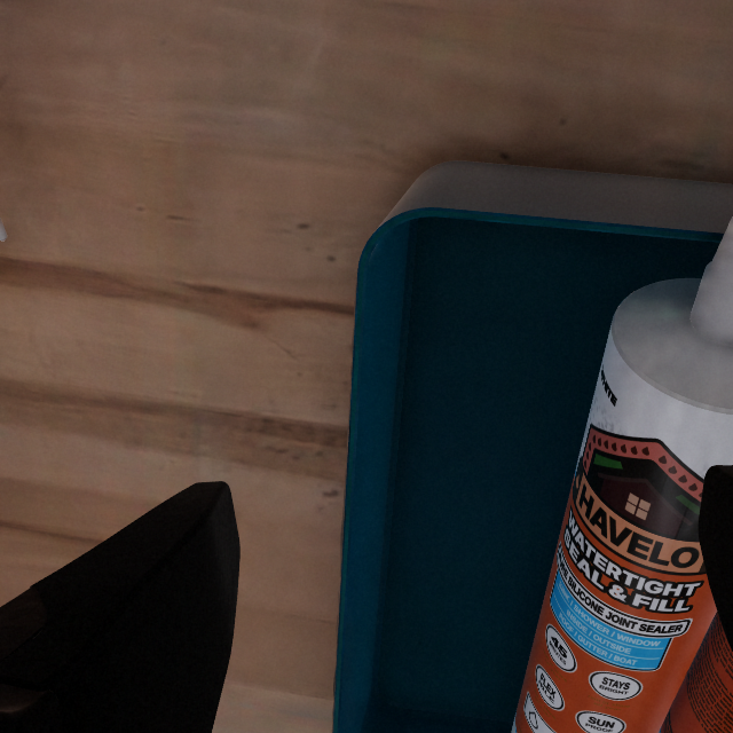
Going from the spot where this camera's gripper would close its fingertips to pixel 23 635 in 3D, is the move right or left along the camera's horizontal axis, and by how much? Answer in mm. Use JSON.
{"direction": "left", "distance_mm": 39}

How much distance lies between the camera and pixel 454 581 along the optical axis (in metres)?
0.335

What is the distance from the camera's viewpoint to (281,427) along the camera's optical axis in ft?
1.026

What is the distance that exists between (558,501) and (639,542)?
0.095 m

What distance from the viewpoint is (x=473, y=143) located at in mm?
256

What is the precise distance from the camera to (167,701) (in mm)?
80

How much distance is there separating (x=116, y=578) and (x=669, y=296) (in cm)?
16.6

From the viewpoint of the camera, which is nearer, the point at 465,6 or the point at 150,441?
the point at 465,6

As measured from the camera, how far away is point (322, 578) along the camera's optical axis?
0.346 meters

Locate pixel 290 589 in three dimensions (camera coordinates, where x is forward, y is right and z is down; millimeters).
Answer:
(350, -31, 89)

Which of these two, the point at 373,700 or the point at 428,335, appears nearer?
the point at 428,335

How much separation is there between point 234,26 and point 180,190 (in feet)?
0.173

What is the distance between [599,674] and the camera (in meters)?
0.258

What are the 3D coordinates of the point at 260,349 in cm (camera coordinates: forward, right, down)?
(29.8, -3.6, -0.6)

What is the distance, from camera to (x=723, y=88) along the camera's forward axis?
0.241 m

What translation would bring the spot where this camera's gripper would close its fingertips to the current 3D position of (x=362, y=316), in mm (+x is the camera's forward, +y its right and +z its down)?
(100, -14, -29)

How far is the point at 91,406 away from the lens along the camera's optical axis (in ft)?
1.042

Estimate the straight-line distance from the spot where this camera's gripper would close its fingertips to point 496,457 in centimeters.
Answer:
19.8

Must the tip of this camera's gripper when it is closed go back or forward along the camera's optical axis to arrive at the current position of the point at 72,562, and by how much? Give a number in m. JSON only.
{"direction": "back", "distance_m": 0.030}

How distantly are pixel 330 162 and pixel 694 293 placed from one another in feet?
0.373

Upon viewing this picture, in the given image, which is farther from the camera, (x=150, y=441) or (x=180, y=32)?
(x=150, y=441)

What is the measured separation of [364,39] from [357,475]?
0.122 m

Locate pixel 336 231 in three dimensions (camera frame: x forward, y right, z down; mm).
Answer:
(274, -10, -42)

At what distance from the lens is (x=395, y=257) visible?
24.6 centimetres

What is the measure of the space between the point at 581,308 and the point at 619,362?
0.079 m

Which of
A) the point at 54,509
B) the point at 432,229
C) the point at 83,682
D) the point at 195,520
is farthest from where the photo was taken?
the point at 54,509

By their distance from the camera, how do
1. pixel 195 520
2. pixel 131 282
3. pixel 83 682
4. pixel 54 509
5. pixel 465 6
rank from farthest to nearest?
pixel 54 509, pixel 131 282, pixel 465 6, pixel 195 520, pixel 83 682
